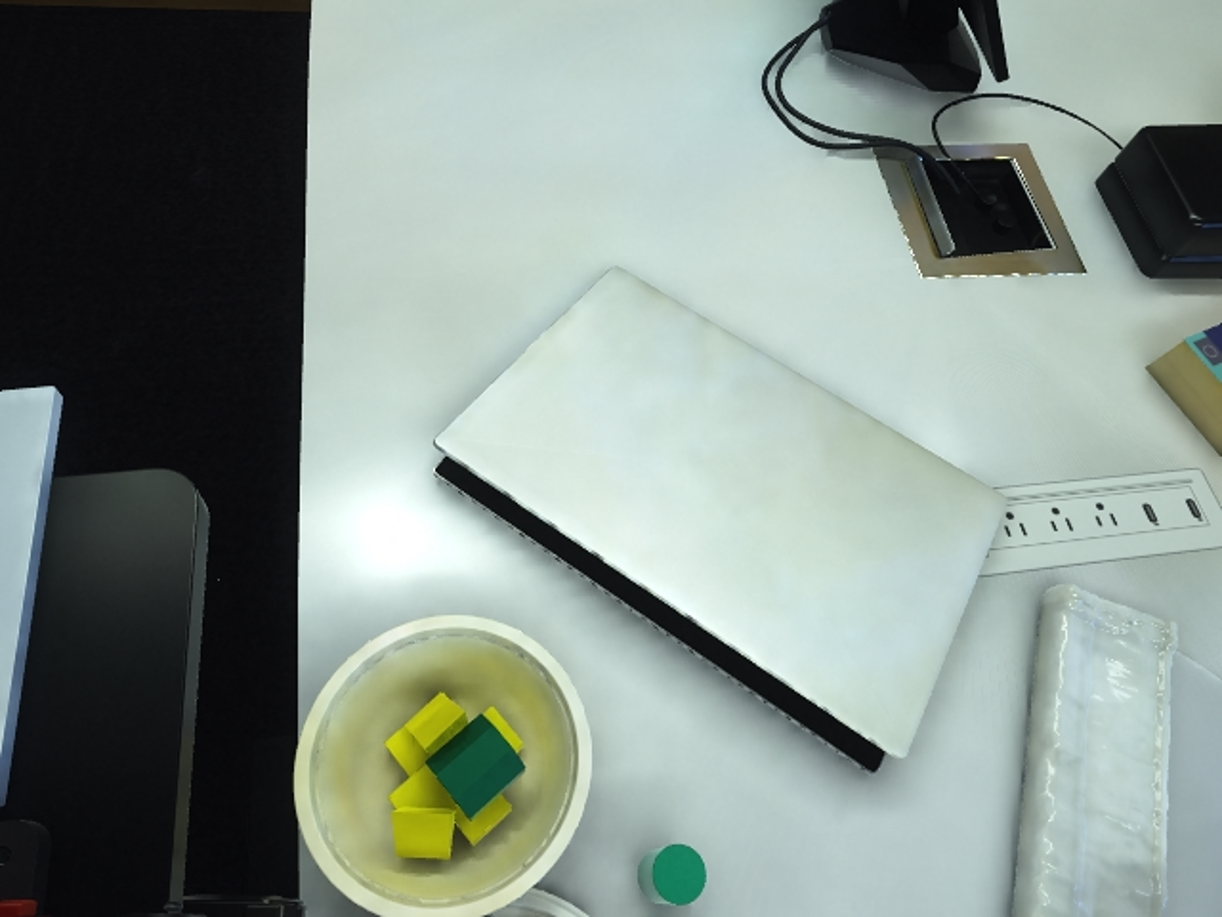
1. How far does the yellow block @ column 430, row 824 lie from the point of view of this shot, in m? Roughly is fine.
I'd say 0.42m.
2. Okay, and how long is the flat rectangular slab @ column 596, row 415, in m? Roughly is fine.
Around 0.34m, longest side.
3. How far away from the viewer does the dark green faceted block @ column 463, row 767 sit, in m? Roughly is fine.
It's about 0.44m away.
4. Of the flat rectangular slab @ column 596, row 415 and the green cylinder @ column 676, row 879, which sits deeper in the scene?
I think the flat rectangular slab.
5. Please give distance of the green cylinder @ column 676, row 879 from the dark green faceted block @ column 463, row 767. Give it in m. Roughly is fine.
roughly 0.12m
